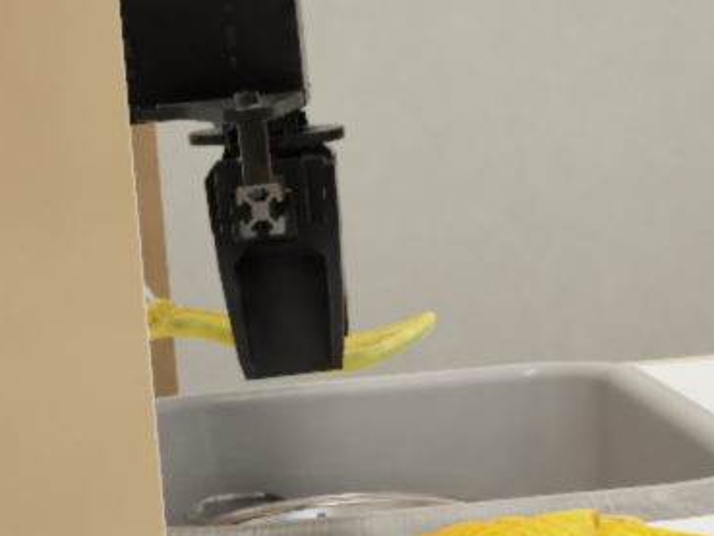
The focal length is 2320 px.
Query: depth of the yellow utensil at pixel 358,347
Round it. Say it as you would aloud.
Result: Twenty-one inches.
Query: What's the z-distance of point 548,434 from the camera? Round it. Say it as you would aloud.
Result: Thirty-one inches.
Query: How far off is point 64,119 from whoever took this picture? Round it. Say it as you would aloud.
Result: Eight inches.
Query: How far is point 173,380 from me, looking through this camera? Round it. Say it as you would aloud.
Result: Thirty-two inches.
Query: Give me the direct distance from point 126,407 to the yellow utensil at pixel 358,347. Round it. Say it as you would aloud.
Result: Fourteen inches.
